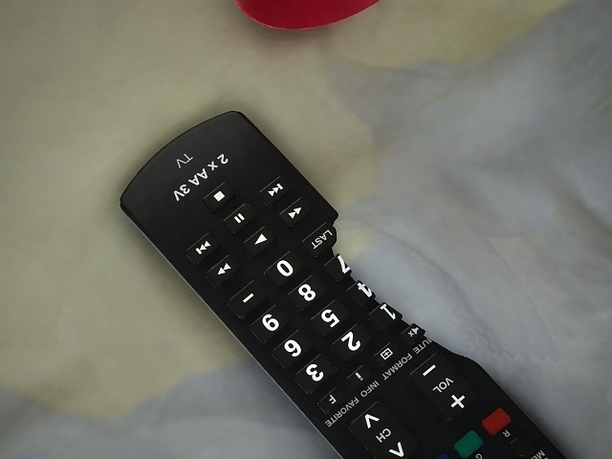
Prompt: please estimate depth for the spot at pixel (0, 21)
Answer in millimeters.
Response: 705

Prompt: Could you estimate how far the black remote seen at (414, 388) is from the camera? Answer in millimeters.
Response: 624

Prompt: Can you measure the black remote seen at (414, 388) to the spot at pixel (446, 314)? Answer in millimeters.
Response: 24

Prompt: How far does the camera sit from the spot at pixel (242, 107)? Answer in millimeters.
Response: 683

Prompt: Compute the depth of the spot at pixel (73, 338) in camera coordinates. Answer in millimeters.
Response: 657

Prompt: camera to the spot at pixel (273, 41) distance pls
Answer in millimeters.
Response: 690

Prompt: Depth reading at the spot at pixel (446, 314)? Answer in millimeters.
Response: 625

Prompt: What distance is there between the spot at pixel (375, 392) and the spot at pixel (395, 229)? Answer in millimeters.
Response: 50

